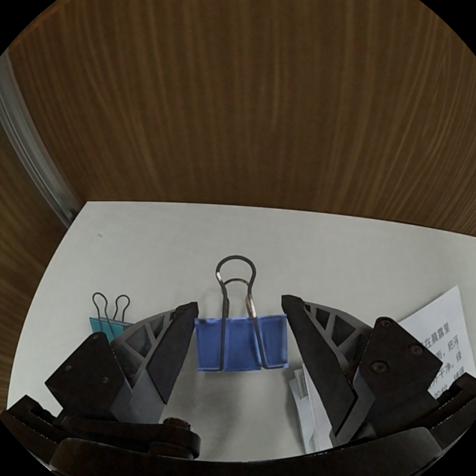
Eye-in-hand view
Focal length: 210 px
Ignoring sideways offset, the teal binder clip at (x=111, y=327) is ahead of the fingertips along the gripper's axis by 1.8 centimeters.
The sideways correction needed to align the end effector with the teal binder clip at (x=111, y=327) is 11.1 centimeters left.
